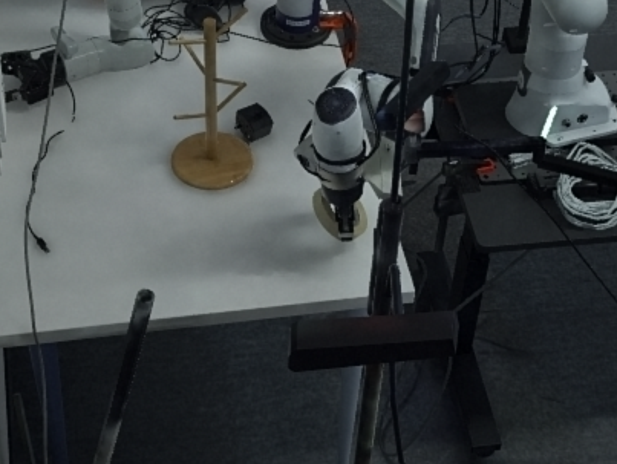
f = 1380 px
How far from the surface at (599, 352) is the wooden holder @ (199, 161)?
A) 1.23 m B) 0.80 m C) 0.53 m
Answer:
A
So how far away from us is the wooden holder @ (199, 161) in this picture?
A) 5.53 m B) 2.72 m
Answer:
B
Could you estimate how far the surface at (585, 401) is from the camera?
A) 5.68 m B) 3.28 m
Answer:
B
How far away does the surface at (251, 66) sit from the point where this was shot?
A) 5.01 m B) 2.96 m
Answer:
B
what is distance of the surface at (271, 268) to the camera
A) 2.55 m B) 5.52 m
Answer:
A
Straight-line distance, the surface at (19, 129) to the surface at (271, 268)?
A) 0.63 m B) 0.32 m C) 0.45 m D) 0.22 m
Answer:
A
